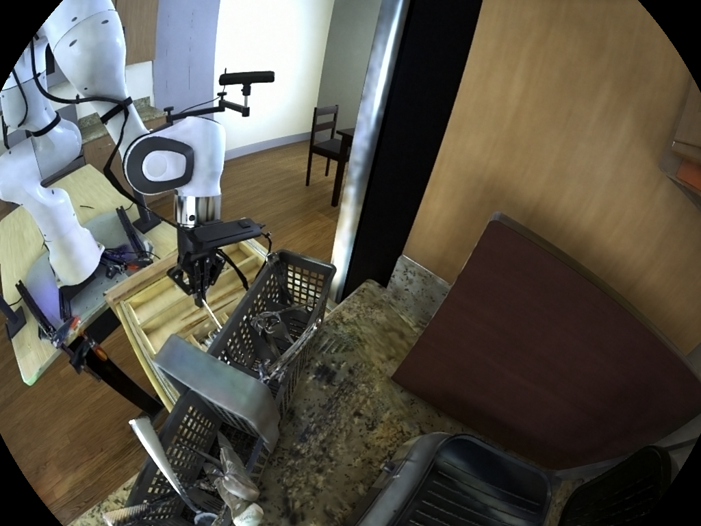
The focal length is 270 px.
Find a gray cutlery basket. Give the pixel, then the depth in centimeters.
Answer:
(227, 399), 15.9 centimeters

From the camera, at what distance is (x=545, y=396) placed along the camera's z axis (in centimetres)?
25.2

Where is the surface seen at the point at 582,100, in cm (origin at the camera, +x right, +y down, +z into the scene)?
(29.2, -20.4, 20.2)

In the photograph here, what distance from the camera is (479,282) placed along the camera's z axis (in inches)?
9.88

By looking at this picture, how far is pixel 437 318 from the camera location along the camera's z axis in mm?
304

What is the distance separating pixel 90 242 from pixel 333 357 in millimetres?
698

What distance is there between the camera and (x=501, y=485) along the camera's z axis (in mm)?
224

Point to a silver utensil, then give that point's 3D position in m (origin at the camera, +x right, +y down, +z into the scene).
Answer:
(164, 498), at (-0.186, 0.235, 0.146)

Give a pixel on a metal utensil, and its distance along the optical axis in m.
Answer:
(264,334), 0.329 m

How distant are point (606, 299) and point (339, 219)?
1.732ft

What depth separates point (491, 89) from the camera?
27.5 centimetres

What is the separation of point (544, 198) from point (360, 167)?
336 mm

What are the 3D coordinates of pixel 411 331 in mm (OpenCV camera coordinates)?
(119, 135, 507)

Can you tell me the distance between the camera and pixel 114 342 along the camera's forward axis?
3.673 feet

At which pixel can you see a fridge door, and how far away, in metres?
[368,102], 0.418 metres

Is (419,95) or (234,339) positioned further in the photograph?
(419,95)

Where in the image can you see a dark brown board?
[568,403]

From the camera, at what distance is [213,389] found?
6.36 inches

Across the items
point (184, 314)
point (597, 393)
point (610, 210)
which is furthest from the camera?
point (184, 314)

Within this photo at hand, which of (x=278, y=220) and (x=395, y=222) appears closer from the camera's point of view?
(x=395, y=222)

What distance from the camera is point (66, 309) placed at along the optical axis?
1.306 ft

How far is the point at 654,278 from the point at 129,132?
879 mm
